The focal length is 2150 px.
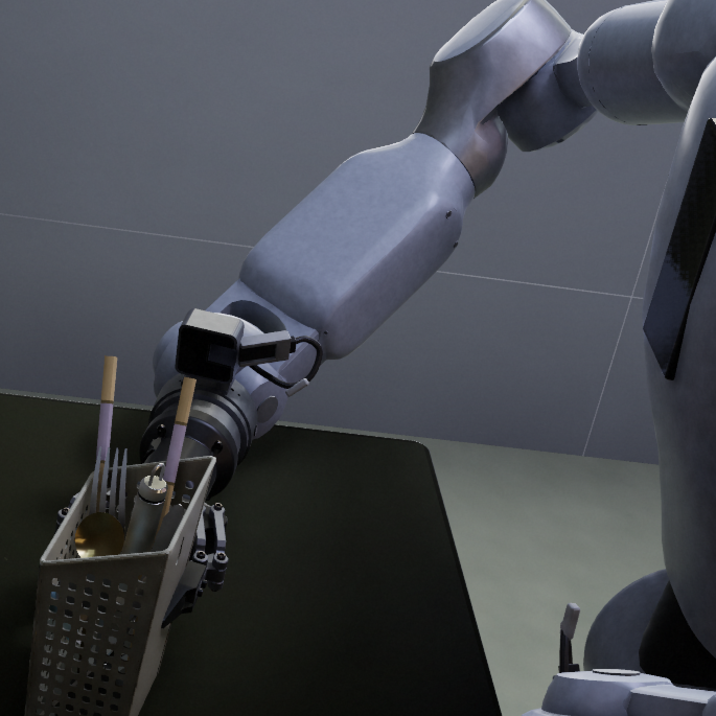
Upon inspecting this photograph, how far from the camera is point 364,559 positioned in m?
1.586

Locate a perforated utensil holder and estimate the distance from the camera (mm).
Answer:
(162, 567), 1251 mm

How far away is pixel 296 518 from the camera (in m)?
1.614

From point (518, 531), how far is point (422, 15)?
0.741m

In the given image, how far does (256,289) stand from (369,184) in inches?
4.65

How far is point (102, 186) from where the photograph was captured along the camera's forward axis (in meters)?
2.962

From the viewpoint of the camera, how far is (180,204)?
299.1 centimetres

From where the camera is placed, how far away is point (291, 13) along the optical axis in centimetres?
286.8

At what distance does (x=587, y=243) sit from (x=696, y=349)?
191.3 cm

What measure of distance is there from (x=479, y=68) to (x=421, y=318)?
1.486m

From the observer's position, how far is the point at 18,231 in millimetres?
2981

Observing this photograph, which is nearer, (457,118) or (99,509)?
(99,509)

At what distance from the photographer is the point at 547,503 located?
3.146m

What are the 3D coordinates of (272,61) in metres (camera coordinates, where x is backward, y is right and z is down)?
(-2.899, -0.115, -0.400)

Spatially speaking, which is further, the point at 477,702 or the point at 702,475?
the point at 477,702

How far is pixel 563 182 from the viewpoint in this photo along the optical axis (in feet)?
9.993

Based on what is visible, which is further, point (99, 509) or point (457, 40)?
point (457, 40)

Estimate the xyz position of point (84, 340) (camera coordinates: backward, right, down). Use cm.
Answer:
(-308.1, -39.3, -2.5)
